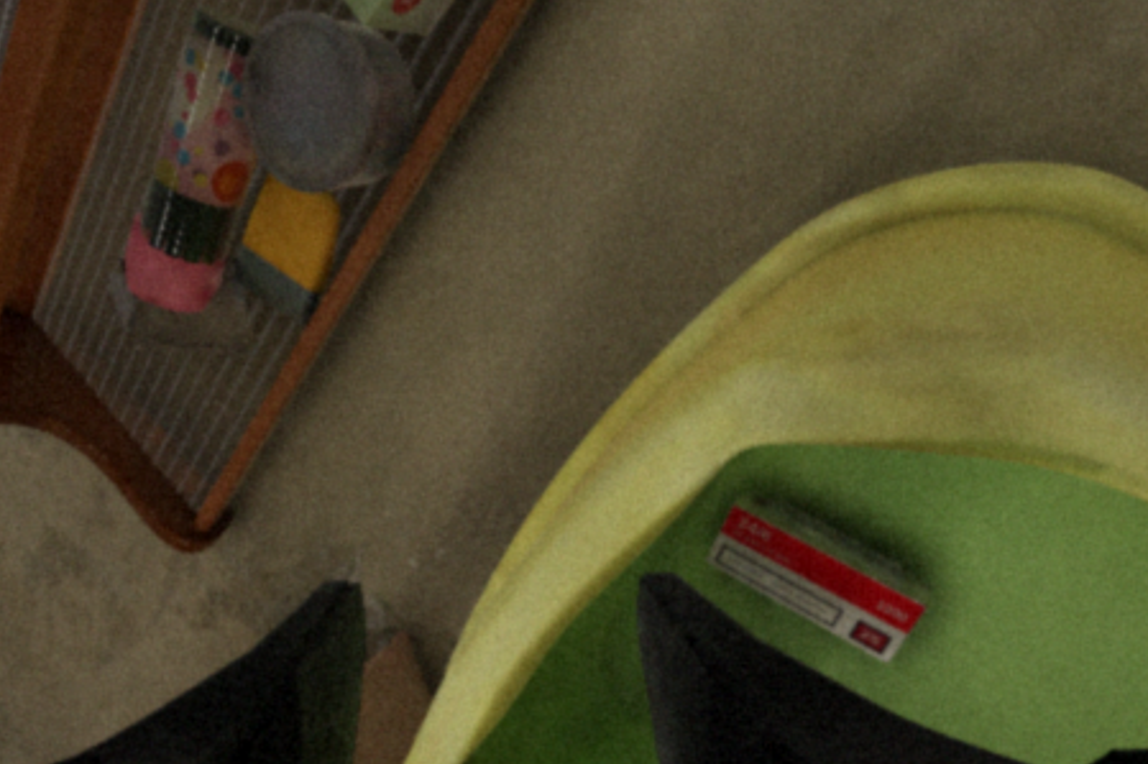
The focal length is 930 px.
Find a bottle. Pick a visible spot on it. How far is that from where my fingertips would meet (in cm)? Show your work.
Where the fingertips would meet: at (494, 572), depth ≈ 14.7 cm
Bottle: at (218, 157), depth ≈ 37.0 cm
Ahead = object depth - fingertip depth = 37.0 - 14.7 = 22.3 cm
Right of the fingertips ≈ -9.9 cm
Down from the fingertips ≈ -14.0 cm
Total distance = √(ahead² + right² + down²) = √(22.3² + (-9.9)² + (-14.0)²) = 28.1 cm
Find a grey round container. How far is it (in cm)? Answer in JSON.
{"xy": [379, 44], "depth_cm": 33.8}
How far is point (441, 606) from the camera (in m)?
0.446
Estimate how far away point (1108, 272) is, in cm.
17.7
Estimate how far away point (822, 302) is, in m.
0.180
